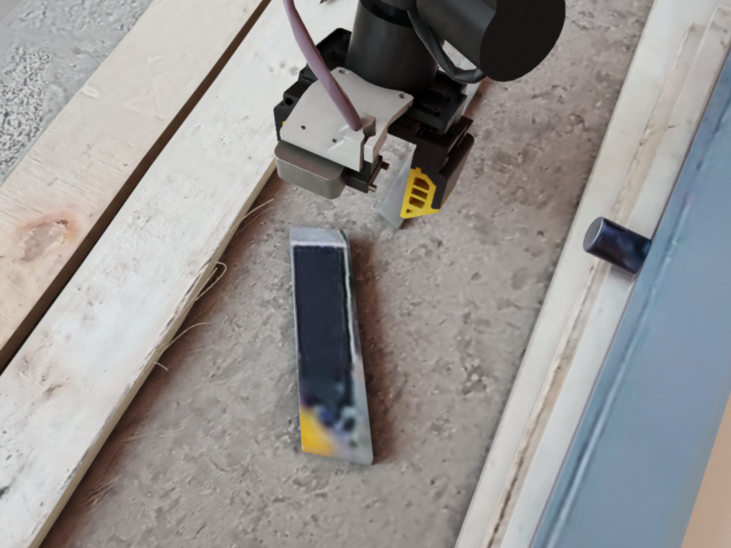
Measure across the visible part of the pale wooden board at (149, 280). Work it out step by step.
Actual size ≈ 8.6 cm
Endpoints: (96, 242), (190, 309)
Size in the image = √((190 − 96)² + (309 − 242)²) = 115 px
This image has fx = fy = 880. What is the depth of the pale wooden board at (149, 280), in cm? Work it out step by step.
Distance from the camera = focal length × actual size ÷ size in the image = 880 × 8.6 ÷ 115 = 65.8 cm
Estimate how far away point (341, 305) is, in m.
0.634
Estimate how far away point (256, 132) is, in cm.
68.6
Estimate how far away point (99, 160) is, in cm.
65.8
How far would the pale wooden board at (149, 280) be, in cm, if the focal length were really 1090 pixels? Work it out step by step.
Distance from the camera = focal length × actual size ÷ size in the image = 1090 × 8.6 ÷ 115 = 81.5 cm
